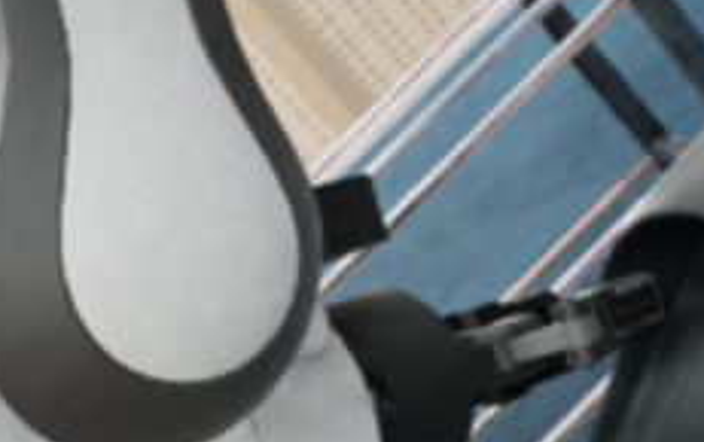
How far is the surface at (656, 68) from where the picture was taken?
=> Approximately 1.098 m.
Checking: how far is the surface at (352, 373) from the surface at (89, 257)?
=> Approximately 0.166 m.
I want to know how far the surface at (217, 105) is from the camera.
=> Approximately 0.342 m.
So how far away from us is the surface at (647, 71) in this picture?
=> Approximately 1.106 m.
